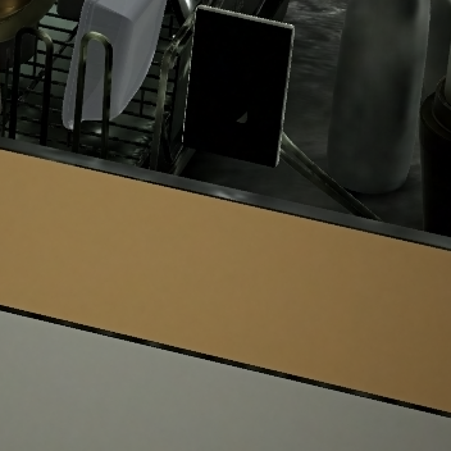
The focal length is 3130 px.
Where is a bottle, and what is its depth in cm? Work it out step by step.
Pixel: (363, 115)
Edges: (338, 58), (424, 69)
Apparent size = sqrt((424 - 338)^2 + (69 - 58)^2) = 87 px
Actual size ≈ 6.9 cm
Depth = focal length * actual size / apparent size = 3130 * 6.9 / 87 = 248.2 cm
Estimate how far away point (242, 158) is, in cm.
230.1
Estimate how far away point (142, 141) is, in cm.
256.0
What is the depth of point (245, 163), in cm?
258.3
